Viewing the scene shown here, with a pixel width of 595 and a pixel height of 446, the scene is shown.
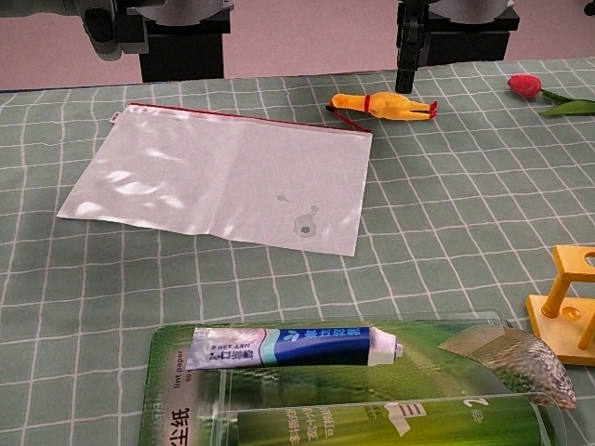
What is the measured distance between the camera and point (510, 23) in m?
1.146

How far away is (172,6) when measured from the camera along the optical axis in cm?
106.9

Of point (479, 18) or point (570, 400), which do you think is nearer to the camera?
point (570, 400)

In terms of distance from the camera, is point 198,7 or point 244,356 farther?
point 198,7

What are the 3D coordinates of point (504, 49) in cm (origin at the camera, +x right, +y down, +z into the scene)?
(36.6, -30.7, 116.8)

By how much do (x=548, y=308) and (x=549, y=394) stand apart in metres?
0.117

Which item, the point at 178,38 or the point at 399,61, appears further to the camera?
the point at 178,38

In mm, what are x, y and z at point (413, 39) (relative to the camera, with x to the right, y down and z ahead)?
(139, -220, 791)

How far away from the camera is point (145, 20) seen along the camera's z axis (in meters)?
1.083

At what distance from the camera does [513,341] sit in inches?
22.94

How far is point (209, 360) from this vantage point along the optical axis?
55.4 cm

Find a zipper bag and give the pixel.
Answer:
(256, 189)

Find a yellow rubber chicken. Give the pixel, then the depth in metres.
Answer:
(375,102), 0.915 metres

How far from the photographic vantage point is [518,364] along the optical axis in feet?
1.831

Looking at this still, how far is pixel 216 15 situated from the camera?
1108 millimetres

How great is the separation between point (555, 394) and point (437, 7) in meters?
0.787

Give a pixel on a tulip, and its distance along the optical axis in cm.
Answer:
(527, 85), 96.1 cm

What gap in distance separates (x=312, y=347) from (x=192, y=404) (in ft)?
0.384

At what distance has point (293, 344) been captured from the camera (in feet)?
1.808

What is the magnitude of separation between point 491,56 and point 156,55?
587 mm
